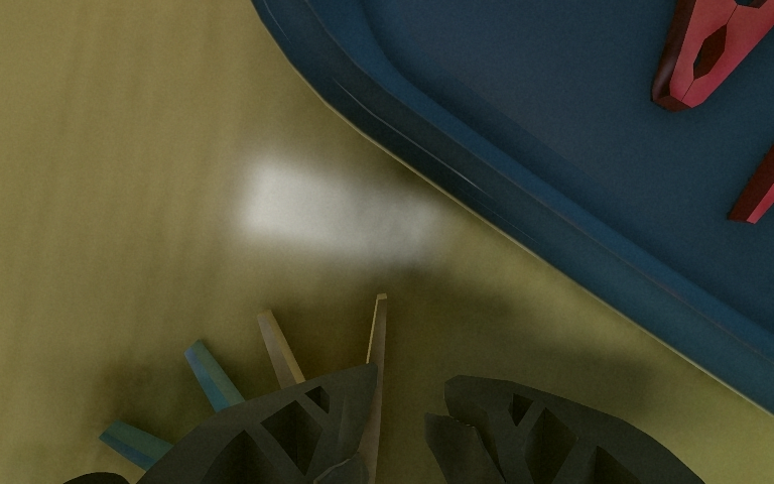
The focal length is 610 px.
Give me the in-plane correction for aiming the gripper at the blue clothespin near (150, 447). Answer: left: 6.0cm, down: 2.2cm
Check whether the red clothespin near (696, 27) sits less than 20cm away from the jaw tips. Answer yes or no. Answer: yes
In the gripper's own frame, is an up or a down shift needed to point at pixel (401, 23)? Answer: up
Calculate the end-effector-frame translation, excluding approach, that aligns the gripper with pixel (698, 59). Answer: right: 7.0cm, up: 6.6cm
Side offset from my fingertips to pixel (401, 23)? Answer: left: 0.2cm
